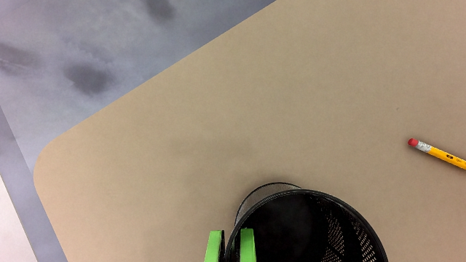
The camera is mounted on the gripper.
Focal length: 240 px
Q: How should I move, left or right, to get my gripper in line with the yellow pencil?
A: right
Q: How far should I advance the hand so its fingertips are level with the yellow pencil?
A: 87mm
